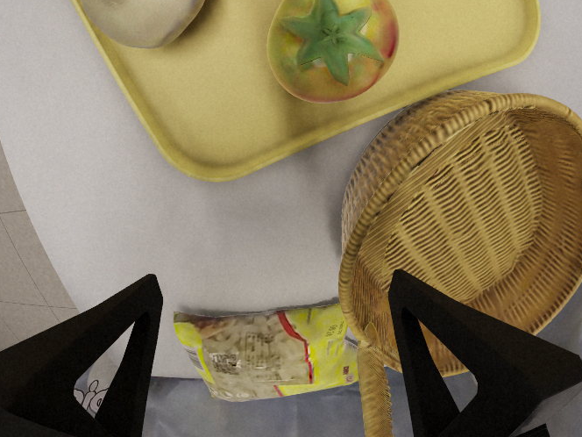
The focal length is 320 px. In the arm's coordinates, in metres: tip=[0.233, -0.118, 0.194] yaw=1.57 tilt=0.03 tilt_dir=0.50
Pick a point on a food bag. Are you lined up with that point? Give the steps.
Food bag: at (299, 349)
Where the gripper would land: (271, 158)
Offset right in the picture ≈ 0.021 m
Offset up in the picture ≈ -0.158 m
Picture right, in the arm's axes = (cos(yaw), sin(yaw)) = (cos(1.57), sin(1.57)) = (0.001, 1.000)
Picture up, in the arm's axes = (-sin(yaw), cos(yaw)) = (-1.000, 0.001)
Move = offset right × picture right + offset up × picture up = 0.021 × (0.001, 1.000) + (-0.158) × (-1.000, 0.001) = (0.158, 0.021) m
New position = tip + move = (0.233, -0.118) + (0.158, 0.021) = (0.391, -0.097) m
Length of the move = √(0.158² + 0.021²) = 0.159 m
Lined up (within 0.02 m)? 0.159 ≥ 0.02, so no
